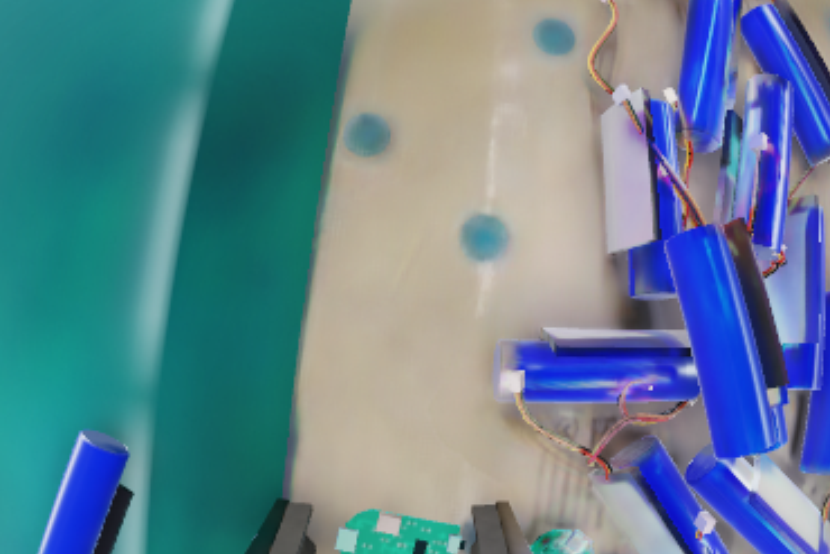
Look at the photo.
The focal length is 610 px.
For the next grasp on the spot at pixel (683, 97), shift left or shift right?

right

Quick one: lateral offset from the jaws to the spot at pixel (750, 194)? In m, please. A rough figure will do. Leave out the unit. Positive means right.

+0.12

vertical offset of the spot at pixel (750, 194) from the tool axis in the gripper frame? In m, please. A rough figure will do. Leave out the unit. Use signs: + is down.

-0.11

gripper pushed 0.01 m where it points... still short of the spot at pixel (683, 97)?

yes

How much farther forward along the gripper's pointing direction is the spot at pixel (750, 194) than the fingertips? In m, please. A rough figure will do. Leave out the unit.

0.01

